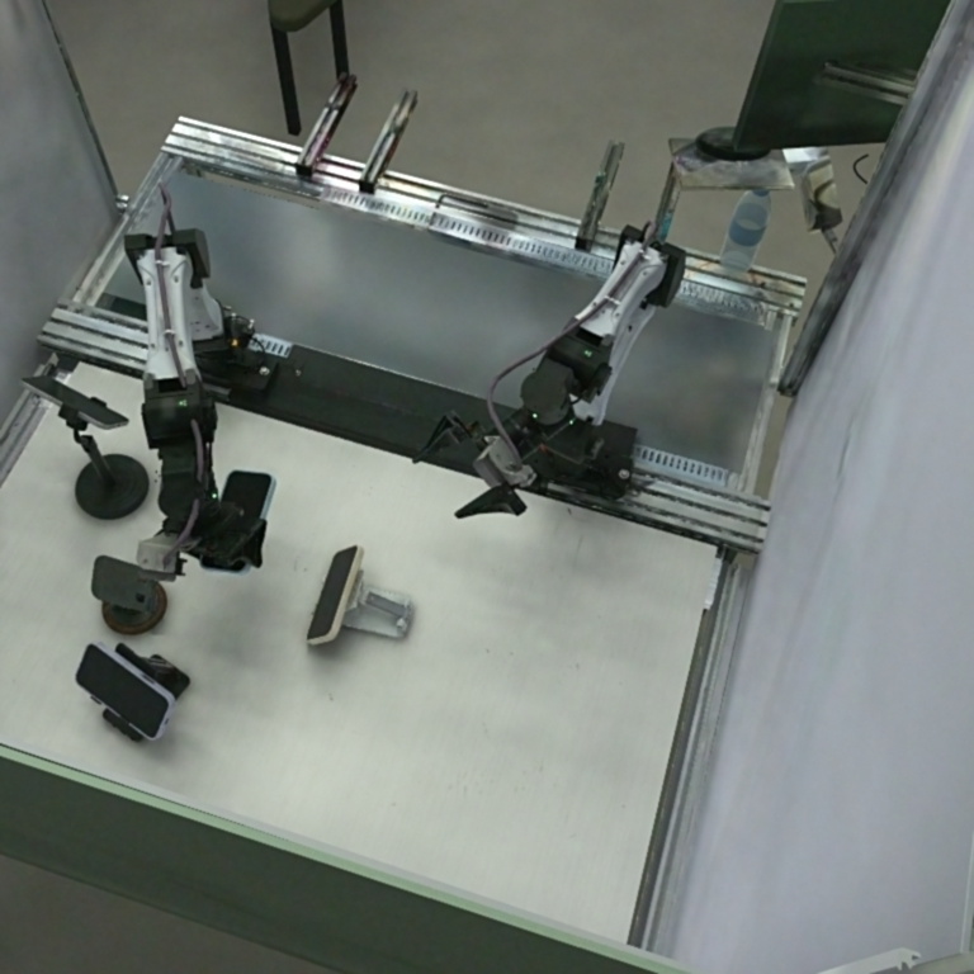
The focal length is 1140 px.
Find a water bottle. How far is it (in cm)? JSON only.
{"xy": [742, 233], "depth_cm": 195.1}
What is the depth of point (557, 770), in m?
1.61
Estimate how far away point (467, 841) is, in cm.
156.4
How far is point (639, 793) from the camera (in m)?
1.60
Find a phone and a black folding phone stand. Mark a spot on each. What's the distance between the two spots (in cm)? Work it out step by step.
Phone: at (346, 562), depth ≈ 168.9 cm
Black folding phone stand: at (168, 681), depth ≈ 164.7 cm
Difference across the image ≈ 30.4 cm
Depth difference = 168.9 - 164.7 = 4.2 cm
Total distance = √(difference across the image² + depth difference²) = √(30.4² + 4.2²) = 30.7 cm
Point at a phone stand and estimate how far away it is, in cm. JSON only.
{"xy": [126, 592], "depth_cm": 163.2}
